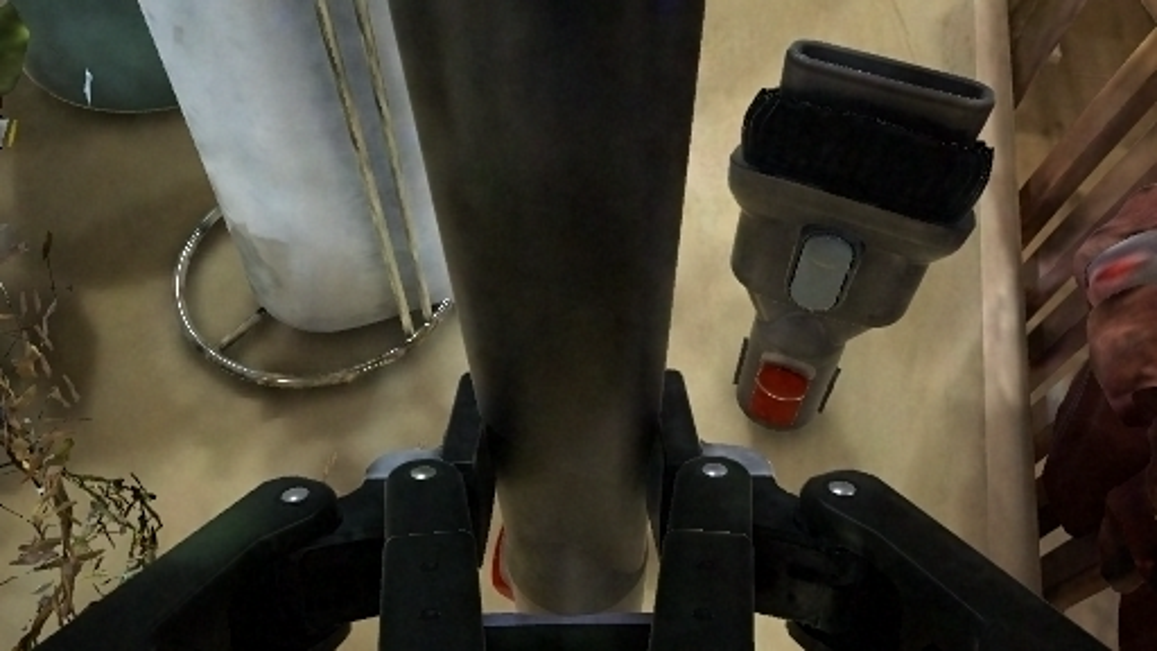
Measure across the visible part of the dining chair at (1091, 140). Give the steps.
Physical span ~ 2.4 cm
Opposite edges: (1072, 124), (1107, 154)
Span in the image = sqrt((1107 - 1072)**2 + (154 - 124)**2) = 46 px
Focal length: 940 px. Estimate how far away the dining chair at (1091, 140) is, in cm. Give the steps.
Depth = focal length * physical span / span in the image = 940 * 2.4 / 46 = 49.0 cm
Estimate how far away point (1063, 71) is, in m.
1.636
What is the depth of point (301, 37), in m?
0.272
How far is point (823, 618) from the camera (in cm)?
14.1
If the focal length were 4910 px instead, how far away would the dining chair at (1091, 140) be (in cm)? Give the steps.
Depth = focal length * physical span / span in the image = 4910 * 2.4 / 46 = 256.2 cm
